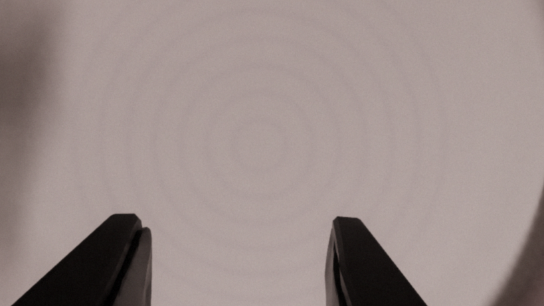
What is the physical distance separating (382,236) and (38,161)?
0.09m

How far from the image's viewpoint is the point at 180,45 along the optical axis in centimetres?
17.2

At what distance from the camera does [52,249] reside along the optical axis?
0.585ft

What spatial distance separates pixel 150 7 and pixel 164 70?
16 millimetres

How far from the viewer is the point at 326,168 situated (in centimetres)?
17.6

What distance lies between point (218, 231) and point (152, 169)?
2.4 cm

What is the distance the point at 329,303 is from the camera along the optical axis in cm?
8.4

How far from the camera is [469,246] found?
178 mm

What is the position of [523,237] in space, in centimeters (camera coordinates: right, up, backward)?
(6.7, -2.2, -17.7)

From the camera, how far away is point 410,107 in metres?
0.17

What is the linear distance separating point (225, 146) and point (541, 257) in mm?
88

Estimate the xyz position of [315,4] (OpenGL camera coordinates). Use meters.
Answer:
(0.011, 0.038, -0.171)

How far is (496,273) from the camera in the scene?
0.586 feet

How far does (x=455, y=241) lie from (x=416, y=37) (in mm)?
55

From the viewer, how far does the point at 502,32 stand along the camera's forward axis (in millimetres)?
172

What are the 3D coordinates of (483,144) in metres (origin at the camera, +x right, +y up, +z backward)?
(0.055, 0.002, -0.175)

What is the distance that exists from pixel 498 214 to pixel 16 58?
13.1 cm

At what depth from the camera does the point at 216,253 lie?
0.585 feet
